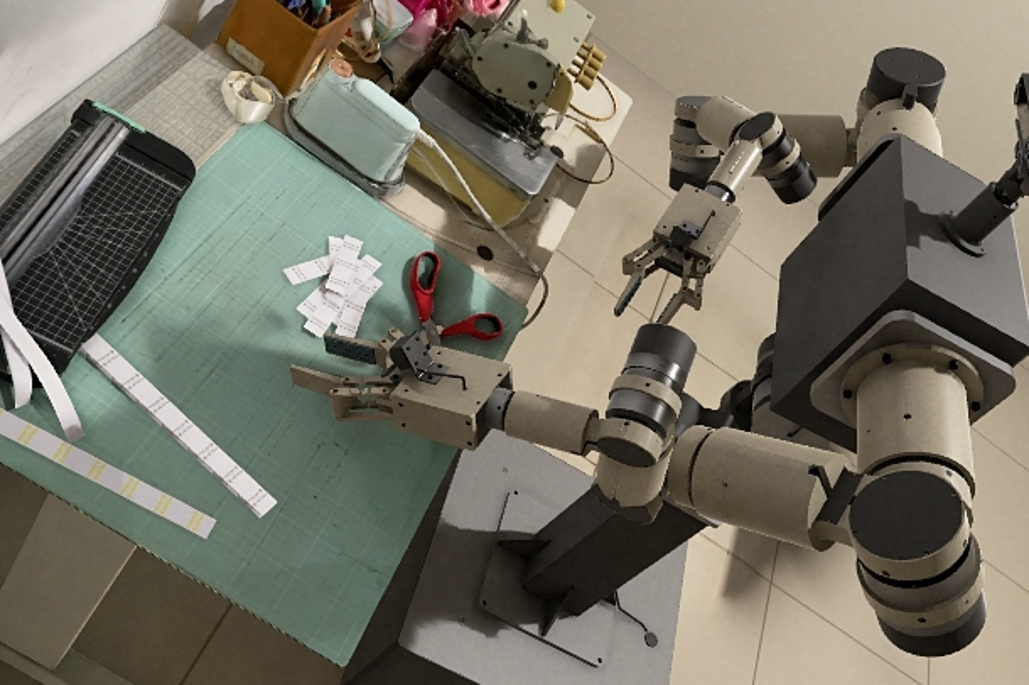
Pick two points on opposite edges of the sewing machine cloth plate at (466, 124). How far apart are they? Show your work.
True size ≈ 21.8 cm
Edge pixels: (418, 89), (545, 182)
Apparent size = sqrt((545 - 418)^2 + (182 - 89)^2) = 157 px
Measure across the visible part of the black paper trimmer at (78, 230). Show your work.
True size ≈ 15.8 cm
Edge pixels: (19, 184), (138, 278)
Apparent size = sqrt((138 - 19)^2 + (278 - 184)^2) = 152 px
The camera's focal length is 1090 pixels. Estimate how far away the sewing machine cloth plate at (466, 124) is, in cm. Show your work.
Distance from the camera = focal length * true size / apparent size = 1090 * 21.8 / 157 = 151.4 cm
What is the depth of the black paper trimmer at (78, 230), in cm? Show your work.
Distance from the camera = focal length * true size / apparent size = 1090 * 15.8 / 152 = 113.3 cm
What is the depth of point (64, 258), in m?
1.150
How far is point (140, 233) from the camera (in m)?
1.221
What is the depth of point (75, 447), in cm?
105.5
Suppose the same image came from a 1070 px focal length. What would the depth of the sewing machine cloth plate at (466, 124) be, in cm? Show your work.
Distance from the camera = focal length * true size / apparent size = 1070 * 21.8 / 157 = 148.6 cm
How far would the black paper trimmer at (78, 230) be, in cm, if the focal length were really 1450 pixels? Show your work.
Distance from the camera = focal length * true size / apparent size = 1450 * 15.8 / 152 = 150.7 cm
